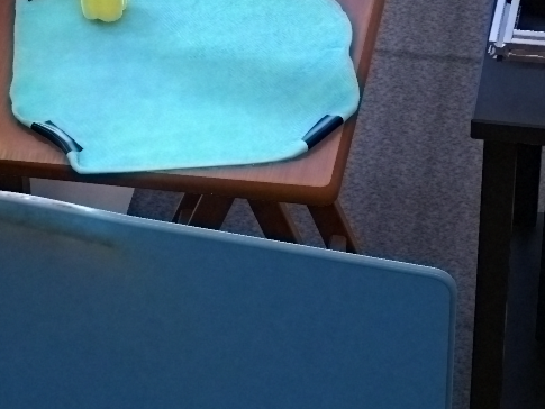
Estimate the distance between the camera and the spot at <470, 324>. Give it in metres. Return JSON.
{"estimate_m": 3.16}
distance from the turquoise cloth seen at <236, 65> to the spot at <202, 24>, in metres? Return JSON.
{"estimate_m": 0.07}
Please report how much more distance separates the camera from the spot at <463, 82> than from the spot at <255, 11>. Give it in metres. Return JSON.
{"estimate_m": 1.07}
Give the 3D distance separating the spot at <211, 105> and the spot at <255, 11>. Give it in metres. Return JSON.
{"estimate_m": 0.14}
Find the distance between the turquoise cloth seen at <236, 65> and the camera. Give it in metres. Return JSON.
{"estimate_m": 2.38}
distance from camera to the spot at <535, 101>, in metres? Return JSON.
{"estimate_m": 2.37}
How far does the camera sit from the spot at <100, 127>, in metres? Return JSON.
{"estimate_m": 2.31}
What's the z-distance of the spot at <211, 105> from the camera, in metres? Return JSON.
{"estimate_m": 2.34}
